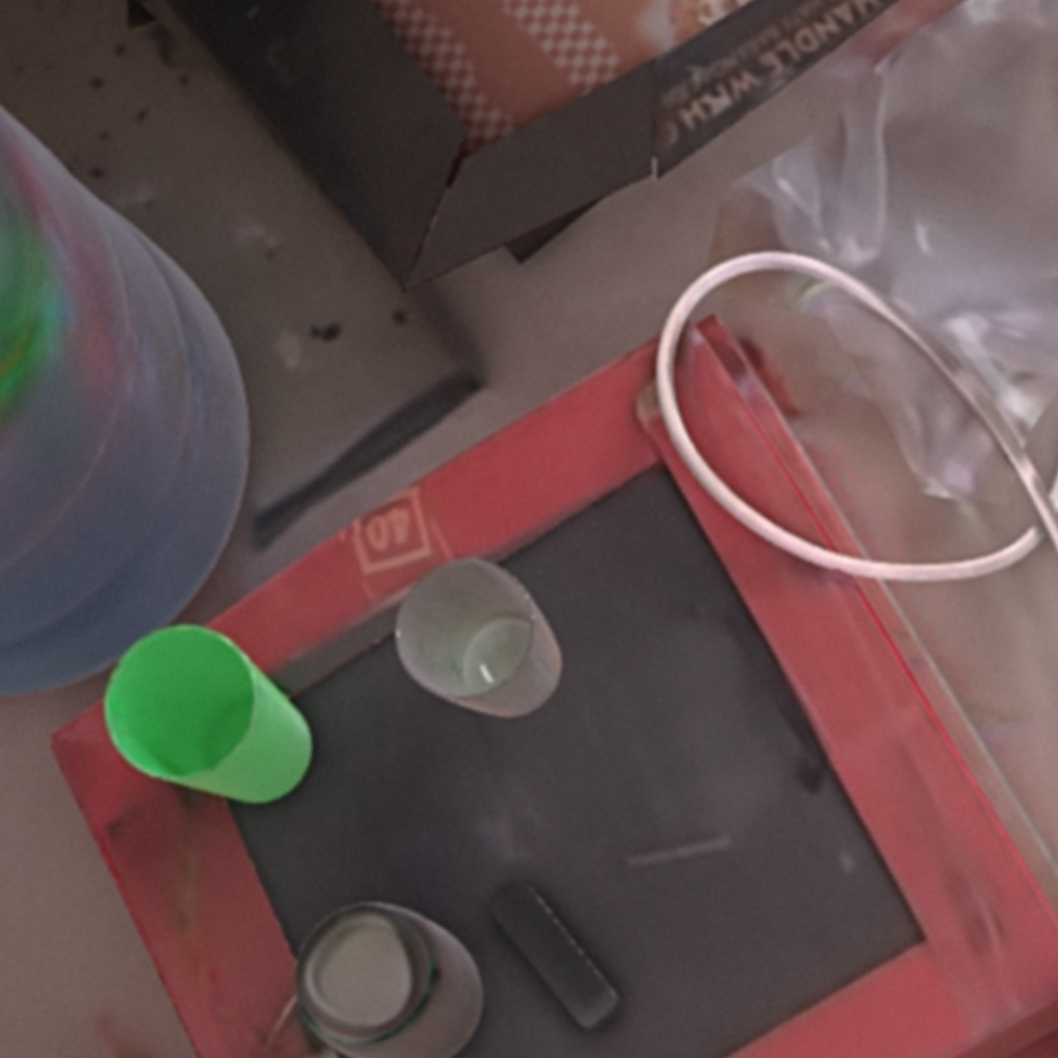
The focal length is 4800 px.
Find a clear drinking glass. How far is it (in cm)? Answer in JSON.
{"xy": [465, 659], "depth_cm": 238.5}
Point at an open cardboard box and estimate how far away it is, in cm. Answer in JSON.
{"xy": [402, 125], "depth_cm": 245.9}
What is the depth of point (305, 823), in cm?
238.6
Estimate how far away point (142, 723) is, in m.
2.316
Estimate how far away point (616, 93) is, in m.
2.445
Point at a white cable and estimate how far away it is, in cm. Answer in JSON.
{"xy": [1024, 467], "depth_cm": 242.8}
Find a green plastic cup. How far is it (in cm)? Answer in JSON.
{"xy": [191, 694], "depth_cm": 235.8}
